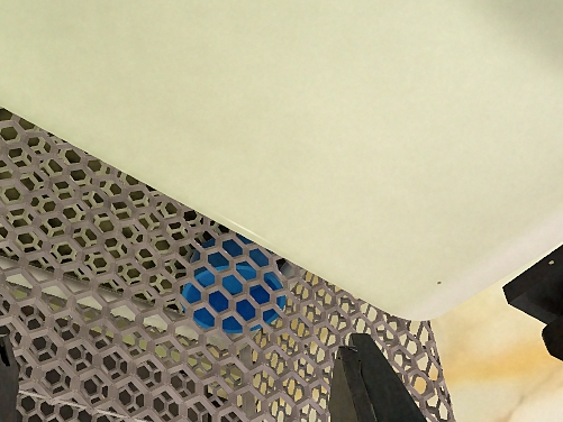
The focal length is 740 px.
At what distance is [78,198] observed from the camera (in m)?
0.495

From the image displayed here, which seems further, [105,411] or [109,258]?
[109,258]

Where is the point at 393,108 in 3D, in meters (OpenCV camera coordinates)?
(0.035, -0.032, 0.234)

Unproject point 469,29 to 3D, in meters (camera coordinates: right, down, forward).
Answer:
(0.054, -0.052, 0.217)

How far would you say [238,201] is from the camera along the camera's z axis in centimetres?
25.7

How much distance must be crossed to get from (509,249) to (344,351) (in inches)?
7.90

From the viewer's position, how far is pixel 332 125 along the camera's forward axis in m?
0.237

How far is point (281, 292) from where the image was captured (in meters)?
0.535

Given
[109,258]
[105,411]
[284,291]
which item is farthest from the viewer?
[284,291]

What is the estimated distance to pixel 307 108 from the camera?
232mm

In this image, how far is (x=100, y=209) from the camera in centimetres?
49.8

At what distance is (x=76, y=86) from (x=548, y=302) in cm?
29.3

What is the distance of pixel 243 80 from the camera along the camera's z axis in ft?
0.734

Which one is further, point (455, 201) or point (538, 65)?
point (455, 201)

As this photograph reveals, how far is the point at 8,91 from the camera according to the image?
0.725 ft

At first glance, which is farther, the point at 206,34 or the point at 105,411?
the point at 105,411

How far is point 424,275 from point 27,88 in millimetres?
161

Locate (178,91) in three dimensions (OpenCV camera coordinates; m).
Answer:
(-0.032, -0.037, 0.225)

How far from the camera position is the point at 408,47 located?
220 millimetres

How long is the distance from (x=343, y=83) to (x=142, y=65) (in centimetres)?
6.1

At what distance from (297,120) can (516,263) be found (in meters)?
0.112

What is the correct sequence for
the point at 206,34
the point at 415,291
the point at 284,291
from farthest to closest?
the point at 284,291 > the point at 415,291 > the point at 206,34

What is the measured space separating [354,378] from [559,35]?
164mm
